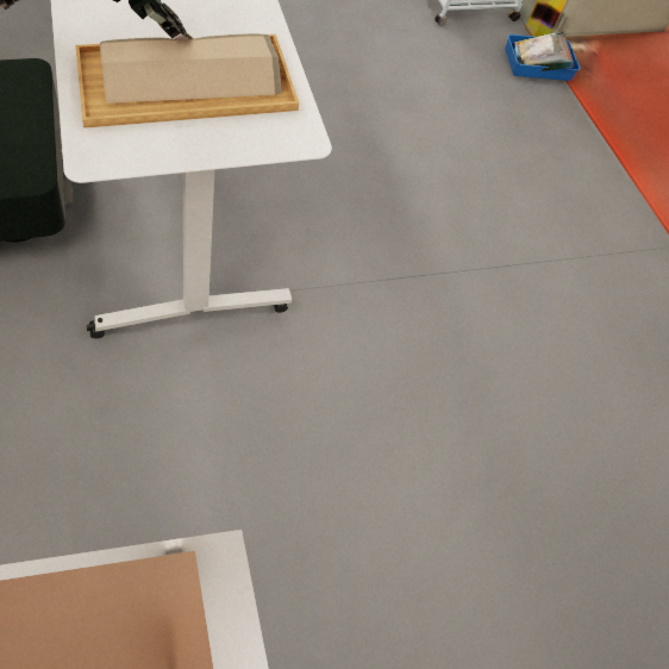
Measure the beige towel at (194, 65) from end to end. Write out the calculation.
Real span: about 41.0 cm
Opposite edges: (102, 70), (278, 61)
Span in pixels = sqrt((278 - 102)^2 + (70 - 61)^2) = 176 px
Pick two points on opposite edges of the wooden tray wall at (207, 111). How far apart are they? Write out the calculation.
Real span: about 49.2 cm
Opposite edges: (82, 121), (296, 104)
Span in pixels = sqrt((296 - 82)^2 + (121 - 104)^2) = 215 px
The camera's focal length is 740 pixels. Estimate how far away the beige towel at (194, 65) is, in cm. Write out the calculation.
Distance from the camera = focal length * real span / span in pixels = 740 * 41.0 / 176 = 172.4 cm
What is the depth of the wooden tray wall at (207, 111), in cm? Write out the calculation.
Distance from the camera = focal length * real span / span in pixels = 740 * 49.2 / 215 = 169.3 cm
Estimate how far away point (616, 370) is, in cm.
237.0
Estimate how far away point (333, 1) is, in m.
3.431
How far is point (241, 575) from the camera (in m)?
1.858
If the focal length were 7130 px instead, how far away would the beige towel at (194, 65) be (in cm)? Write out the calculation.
Distance from the camera = focal length * real span / span in pixels = 7130 * 41.0 / 176 = 1661.0 cm
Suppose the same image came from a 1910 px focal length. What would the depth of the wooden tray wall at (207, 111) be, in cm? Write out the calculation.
Distance from the camera = focal length * real span / span in pixels = 1910 * 49.2 / 215 = 437.1 cm
